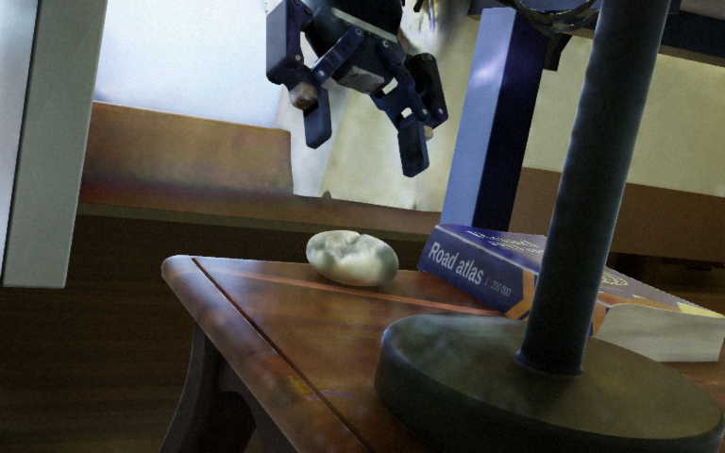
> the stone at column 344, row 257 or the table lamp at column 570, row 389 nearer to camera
the table lamp
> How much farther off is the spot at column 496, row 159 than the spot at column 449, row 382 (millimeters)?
709 millimeters
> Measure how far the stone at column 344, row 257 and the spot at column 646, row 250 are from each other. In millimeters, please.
1273 millimeters
